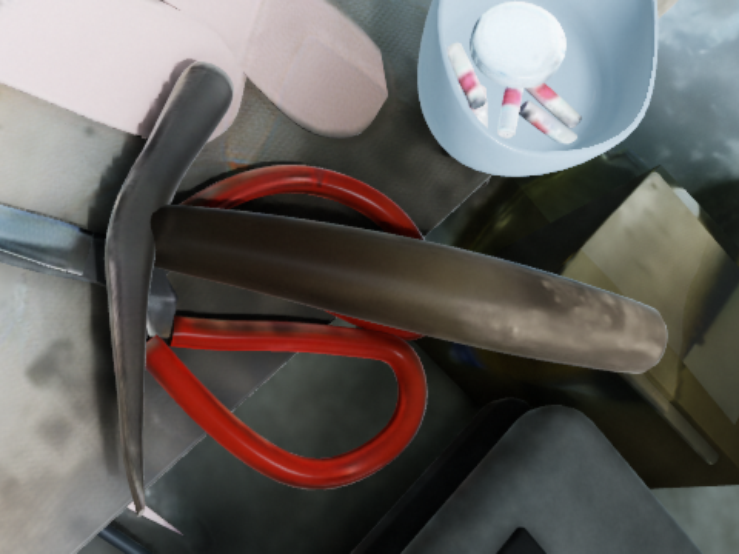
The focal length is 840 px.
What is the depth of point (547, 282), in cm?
28.3
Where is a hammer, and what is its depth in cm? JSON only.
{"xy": [376, 291], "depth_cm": 26.8}
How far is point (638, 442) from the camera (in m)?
0.78
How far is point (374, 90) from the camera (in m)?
0.33
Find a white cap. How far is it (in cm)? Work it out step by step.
Location: (496, 45)
Endpoints: (475, 23), (560, 66)
Size in pixels = sqrt((560 - 475)^2 + (66 - 23)^2) = 95 px
Actual size: about 3.9 cm
Distance from the camera = focal length * actual size / size in pixels = 840 * 3.9 / 95 = 34.5 cm
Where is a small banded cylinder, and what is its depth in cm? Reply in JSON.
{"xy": [516, 94], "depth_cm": 34.4}
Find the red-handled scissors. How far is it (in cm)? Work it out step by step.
Location: (224, 427)
Endpoints: (256, 470), (293, 321)
Size in pixels = sqrt((293 - 256)^2 + (470 - 321)^2) = 154 px
Actual size: about 5.1 cm
Distance from the camera = focal length * actual size / size in pixels = 840 * 5.1 / 154 = 27.8 cm
